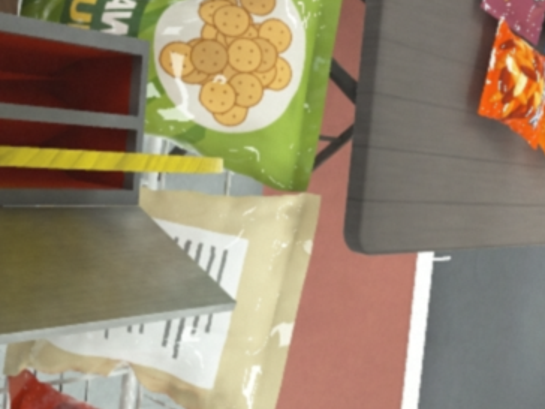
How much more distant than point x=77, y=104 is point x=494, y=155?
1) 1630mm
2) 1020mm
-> 2
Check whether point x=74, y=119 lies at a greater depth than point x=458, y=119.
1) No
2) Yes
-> 1
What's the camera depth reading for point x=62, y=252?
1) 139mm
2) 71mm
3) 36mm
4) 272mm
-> 4
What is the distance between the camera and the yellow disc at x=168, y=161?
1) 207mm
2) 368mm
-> 1
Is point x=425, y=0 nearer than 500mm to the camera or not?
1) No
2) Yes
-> 1
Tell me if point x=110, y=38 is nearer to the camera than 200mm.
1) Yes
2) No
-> 2
